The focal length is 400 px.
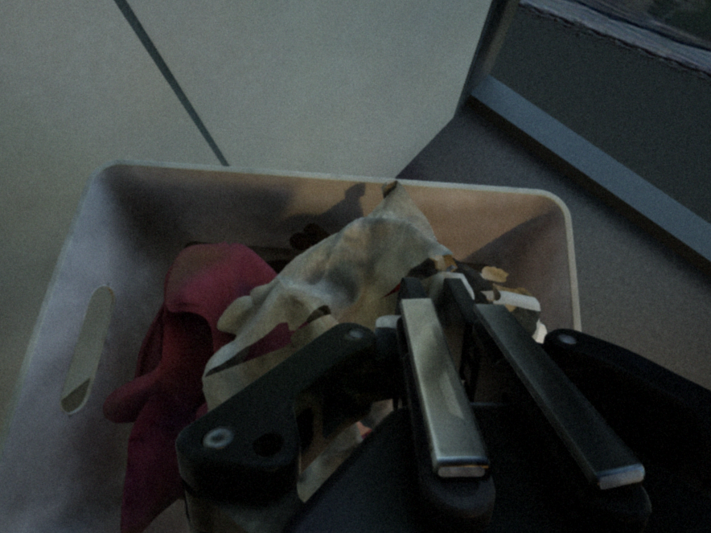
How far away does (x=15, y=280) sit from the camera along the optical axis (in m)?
0.576

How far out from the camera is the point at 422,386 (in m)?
0.082

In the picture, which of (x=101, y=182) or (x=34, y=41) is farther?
(x=34, y=41)

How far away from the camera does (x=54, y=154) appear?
19.42 inches

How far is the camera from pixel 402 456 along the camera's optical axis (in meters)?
0.077

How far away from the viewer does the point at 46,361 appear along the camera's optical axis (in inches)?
11.78

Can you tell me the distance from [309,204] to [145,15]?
0.322m

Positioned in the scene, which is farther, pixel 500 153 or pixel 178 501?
pixel 500 153

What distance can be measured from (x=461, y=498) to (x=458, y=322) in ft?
0.258

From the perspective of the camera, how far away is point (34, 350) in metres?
0.289

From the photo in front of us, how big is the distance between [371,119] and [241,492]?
1.144m

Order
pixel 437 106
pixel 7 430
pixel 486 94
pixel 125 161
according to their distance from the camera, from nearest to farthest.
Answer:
pixel 7 430 < pixel 125 161 < pixel 437 106 < pixel 486 94

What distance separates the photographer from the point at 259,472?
0.235 feet

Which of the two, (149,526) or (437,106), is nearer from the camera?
(149,526)

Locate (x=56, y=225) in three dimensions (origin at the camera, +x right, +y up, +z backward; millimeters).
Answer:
(-411, 57, -565)

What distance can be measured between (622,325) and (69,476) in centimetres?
172.2

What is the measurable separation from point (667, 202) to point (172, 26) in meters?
1.822

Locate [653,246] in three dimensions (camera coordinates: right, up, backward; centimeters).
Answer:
(121.3, 8.3, -159.4)

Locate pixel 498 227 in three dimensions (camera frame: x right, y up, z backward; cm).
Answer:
(13.2, 3.7, -36.6)

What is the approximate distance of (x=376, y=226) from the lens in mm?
213

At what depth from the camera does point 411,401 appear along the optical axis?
83mm

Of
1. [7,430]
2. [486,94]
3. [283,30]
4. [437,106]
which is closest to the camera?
[7,430]

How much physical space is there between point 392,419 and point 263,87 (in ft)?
2.353
